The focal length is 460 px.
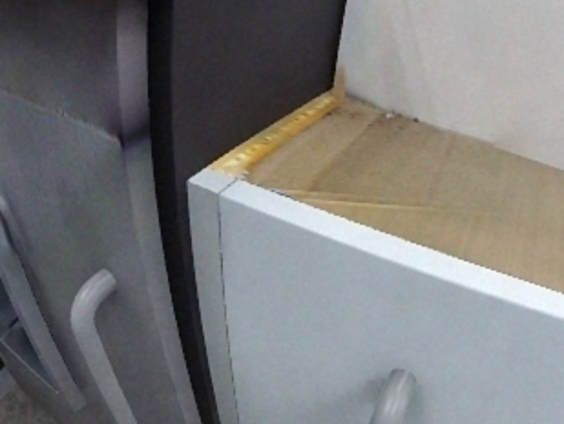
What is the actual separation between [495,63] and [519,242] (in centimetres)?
9.0

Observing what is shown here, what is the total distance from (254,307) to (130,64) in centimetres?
9.8

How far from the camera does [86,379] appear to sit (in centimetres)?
28.8

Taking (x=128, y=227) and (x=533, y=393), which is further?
(x=128, y=227)

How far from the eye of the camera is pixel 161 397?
225 millimetres

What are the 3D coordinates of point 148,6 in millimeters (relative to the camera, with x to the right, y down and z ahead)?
(-42, -59, 124)

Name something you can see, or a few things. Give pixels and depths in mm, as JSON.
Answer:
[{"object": "grey appliance", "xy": [22, 185], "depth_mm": 193}]

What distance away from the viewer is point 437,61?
0.636 ft

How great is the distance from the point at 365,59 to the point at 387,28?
20 mm

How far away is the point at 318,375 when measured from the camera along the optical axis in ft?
0.577

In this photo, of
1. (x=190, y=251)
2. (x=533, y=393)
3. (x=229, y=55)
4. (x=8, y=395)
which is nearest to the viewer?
(x=533, y=393)

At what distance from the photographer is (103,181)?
0.497 feet

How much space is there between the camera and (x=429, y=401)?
0.152m

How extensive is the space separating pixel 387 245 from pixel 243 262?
0.054 meters

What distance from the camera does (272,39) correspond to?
6.78 inches

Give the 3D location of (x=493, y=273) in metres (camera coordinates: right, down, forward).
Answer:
(0.062, 0.019, 0.124)

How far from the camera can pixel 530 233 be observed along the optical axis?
14.2cm

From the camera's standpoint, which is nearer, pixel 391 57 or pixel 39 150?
pixel 39 150
